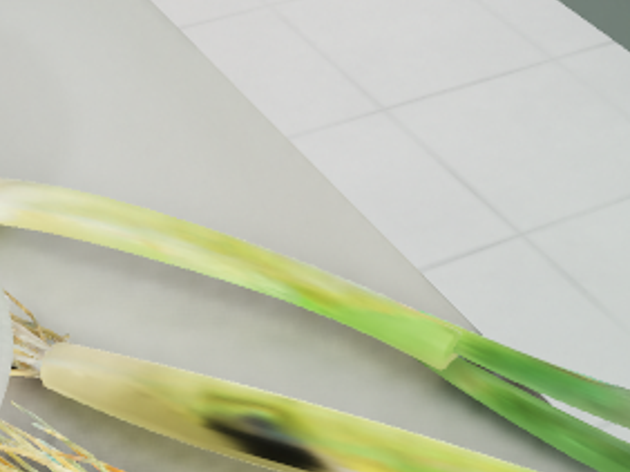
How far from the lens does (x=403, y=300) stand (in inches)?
24.39

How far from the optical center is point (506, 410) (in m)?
0.570

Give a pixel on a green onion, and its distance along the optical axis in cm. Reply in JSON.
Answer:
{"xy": [307, 444], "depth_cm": 52.2}

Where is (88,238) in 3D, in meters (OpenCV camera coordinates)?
(-0.084, 0.001, 0.596)

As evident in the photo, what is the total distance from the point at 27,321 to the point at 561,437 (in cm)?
18.9

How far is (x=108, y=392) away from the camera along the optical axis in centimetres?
54.0

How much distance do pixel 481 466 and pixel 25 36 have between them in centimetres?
32.9

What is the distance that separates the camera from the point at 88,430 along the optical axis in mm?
551

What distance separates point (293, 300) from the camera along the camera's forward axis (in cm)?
59.5

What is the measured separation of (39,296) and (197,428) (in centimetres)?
10.5

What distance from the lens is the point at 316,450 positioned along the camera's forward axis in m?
0.521

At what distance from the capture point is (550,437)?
0.564 meters

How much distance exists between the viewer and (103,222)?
1.942ft

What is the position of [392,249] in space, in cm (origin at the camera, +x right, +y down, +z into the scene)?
(3.0, 0.5, 64.3)
